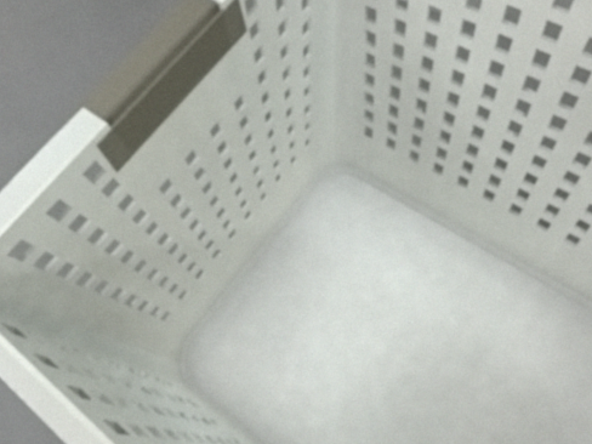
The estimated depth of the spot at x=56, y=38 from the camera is 857 millimetres.
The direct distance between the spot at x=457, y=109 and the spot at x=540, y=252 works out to 121 millimetres.
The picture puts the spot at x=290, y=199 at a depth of 455 millimetres.
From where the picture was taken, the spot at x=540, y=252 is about 407 millimetres away.
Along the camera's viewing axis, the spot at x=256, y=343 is 436 millimetres out.
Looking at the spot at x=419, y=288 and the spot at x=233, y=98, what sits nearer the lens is the spot at x=233, y=98.
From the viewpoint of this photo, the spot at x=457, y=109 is 349 millimetres away.
